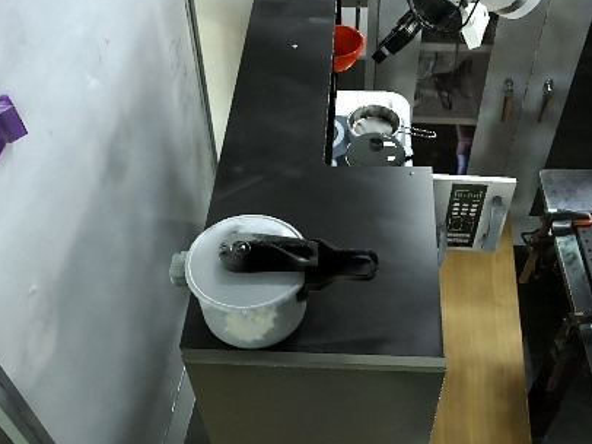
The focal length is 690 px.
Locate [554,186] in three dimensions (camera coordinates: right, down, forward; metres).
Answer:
(0.580, -0.080, 1.530)

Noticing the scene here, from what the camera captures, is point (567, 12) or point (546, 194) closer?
point (546, 194)

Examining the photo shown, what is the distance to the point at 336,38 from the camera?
1390mm

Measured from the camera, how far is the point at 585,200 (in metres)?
1.497

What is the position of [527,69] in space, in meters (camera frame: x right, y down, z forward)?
(0.633, -0.416, 1.890)

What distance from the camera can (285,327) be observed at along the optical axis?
0.740 m

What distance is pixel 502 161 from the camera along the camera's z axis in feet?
7.015

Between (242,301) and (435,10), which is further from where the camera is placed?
(435,10)

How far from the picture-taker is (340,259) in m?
0.711

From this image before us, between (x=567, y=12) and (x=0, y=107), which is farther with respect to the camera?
(x=567, y=12)

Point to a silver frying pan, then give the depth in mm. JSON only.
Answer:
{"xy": [362, 121], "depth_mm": 1576}

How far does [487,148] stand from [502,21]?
0.431 m

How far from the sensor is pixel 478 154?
2.127 meters

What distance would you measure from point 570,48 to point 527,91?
16.3 cm

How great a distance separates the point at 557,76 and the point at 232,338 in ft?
4.905

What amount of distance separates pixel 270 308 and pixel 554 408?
1.306 metres

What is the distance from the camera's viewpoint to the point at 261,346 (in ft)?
2.455

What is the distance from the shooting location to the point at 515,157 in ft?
6.955

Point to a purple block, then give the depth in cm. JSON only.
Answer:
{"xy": [5, 113], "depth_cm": 86.6}
